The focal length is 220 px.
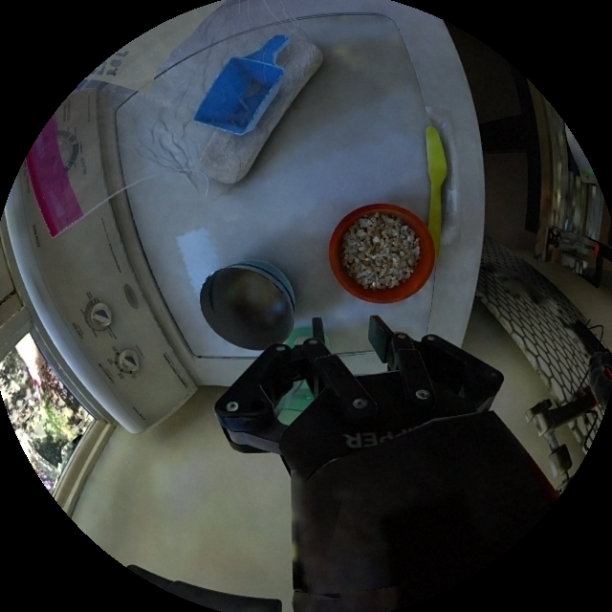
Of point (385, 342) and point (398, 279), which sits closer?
point (385, 342)

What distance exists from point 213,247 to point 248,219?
2.50 inches

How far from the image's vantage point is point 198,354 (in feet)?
1.30

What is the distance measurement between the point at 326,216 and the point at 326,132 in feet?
0.32

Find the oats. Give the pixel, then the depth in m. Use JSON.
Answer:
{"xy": [375, 251], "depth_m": 0.226}

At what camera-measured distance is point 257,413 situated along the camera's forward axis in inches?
2.86

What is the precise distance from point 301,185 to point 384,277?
140 mm

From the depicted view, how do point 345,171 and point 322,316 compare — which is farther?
point 322,316

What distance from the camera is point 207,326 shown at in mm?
347

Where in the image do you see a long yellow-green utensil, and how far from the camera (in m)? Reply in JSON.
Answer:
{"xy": [437, 170], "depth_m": 0.186}

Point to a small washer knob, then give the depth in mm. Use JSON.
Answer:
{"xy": [98, 314], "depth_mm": 232}

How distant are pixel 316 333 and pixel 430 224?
0.20 metres

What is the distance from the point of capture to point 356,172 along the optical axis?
8.00 inches

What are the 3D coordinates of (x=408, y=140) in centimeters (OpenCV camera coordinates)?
(11.5, -18.6, 17.6)

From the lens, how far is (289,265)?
10.58 inches

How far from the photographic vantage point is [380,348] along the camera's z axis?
0.471 ft

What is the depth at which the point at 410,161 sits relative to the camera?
0.620ft

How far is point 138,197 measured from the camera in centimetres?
23.7

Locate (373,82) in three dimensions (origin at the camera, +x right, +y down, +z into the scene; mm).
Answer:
(75, -247, 143)

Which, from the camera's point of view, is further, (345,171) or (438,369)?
(345,171)

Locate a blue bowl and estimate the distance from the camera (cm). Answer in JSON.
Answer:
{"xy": [271, 270], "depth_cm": 23.7}
